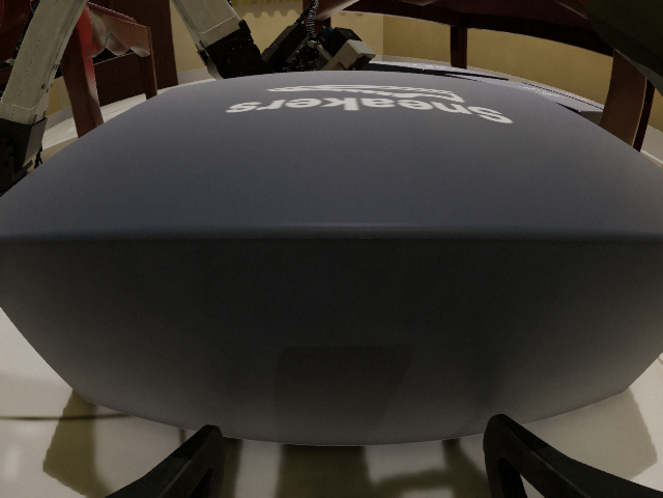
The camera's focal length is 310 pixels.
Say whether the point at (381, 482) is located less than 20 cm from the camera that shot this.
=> Yes
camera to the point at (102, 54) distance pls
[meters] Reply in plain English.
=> Along the camera's viewing axis, the point at (102, 54) is 0.684 m out.
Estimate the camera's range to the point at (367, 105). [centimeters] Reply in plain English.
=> The z-distance from the camera to the point at (367, 105) is 11.6 cm.
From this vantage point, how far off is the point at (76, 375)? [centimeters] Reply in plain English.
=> The range from the camera to the point at (76, 375) is 9.8 cm.
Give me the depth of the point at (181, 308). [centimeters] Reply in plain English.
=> Measured from the camera, the point at (181, 308) is 6.2 cm away.
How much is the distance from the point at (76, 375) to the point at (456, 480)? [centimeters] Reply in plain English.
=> In the real scene, the point at (76, 375) and the point at (456, 480) are separated by 17.6 cm, point to point.
